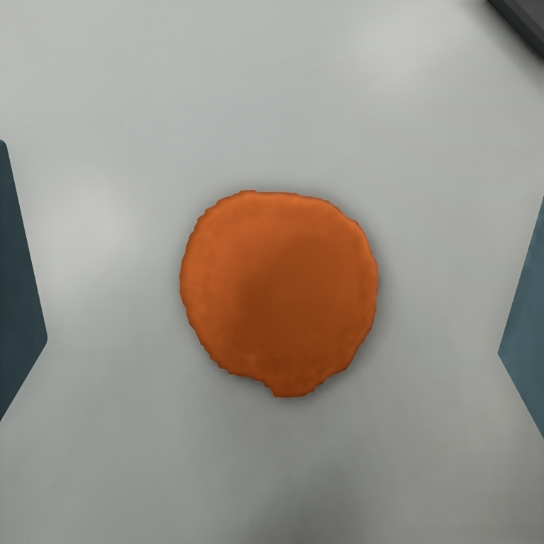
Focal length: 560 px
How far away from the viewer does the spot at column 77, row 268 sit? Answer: around 5.0 inches
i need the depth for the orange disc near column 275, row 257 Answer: around 4.8 inches
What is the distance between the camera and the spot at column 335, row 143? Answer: around 5.2 inches
